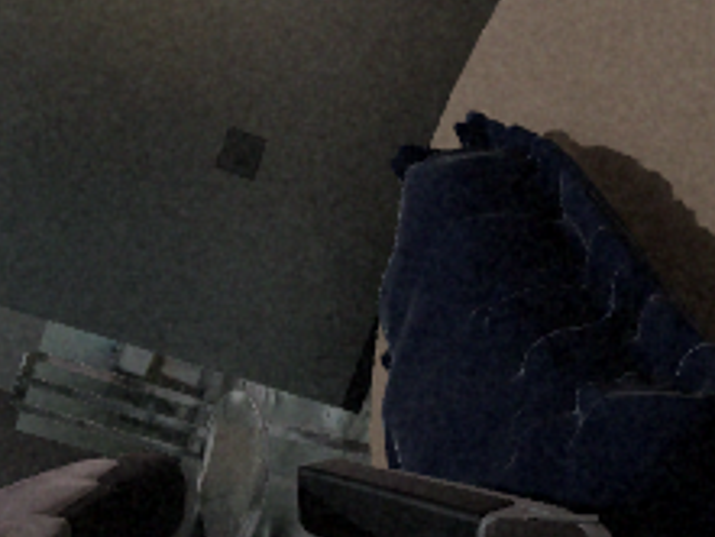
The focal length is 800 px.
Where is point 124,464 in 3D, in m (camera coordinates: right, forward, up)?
(-0.044, 0.141, -0.036)

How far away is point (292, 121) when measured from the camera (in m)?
1.629

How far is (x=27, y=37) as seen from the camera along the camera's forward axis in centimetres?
147.2

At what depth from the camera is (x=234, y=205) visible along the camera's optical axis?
1.640 meters

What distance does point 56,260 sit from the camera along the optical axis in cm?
158.0

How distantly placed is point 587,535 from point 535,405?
2.32 inches

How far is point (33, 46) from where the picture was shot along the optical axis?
147.9 centimetres

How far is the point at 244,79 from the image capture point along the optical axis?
62.49 inches

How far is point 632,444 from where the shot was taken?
5.61 inches

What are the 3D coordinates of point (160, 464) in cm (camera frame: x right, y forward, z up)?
(-3.8, 14.4, -3.6)

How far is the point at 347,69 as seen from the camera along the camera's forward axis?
1.631 m

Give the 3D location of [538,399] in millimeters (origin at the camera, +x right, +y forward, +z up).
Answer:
(35, 173, -27)

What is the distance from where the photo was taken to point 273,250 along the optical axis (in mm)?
1681
